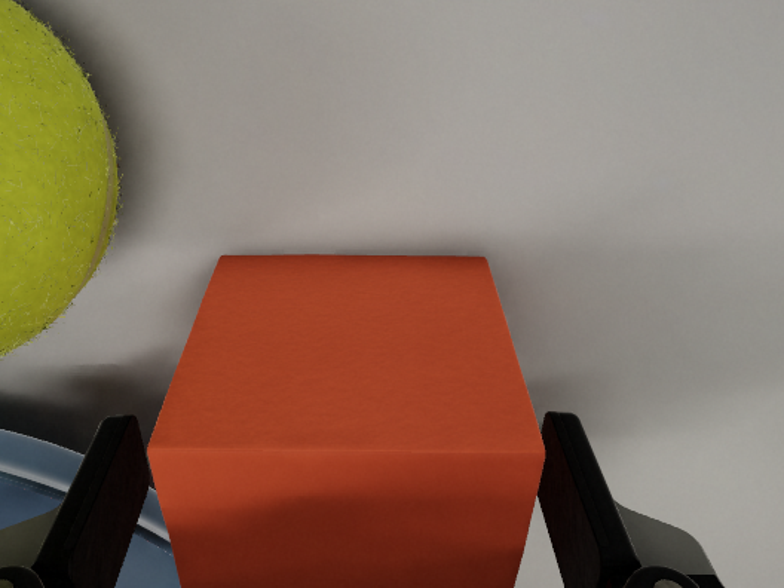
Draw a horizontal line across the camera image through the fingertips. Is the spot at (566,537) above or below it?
Below
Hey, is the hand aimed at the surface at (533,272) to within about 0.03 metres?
Nope
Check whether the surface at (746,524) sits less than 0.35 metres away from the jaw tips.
Yep
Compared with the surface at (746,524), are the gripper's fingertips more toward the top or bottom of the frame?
Top
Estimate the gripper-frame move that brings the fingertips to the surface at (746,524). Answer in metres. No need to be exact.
right 0.12 / down 0.07 / forward 0.02
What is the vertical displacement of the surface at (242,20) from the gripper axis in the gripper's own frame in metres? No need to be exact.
up 0.08
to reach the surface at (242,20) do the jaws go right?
Nope
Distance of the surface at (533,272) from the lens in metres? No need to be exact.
0.15
